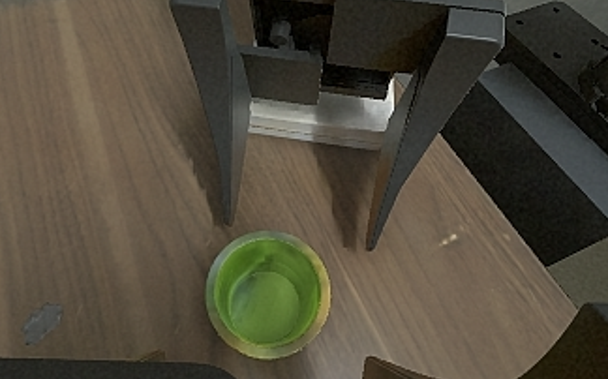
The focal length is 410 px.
relative depth the point at [143, 98] wrt the green cup near [254, 301] (centimeters)	5.7
relative depth the point at [98, 107] wrt the point at [363, 303] (centimeters)	3.7
relative depth the point at [154, 218] wrt the point at [456, 40] (centimeters)	9.1
sensor-to-point at [449, 231] distance (centimeters)	25.4
point-to-point distance the green cup near [254, 301]–the point at [143, 98] (centimeters)	16.0
estimated depth of the point at [21, 106] (centimeters)	25.8
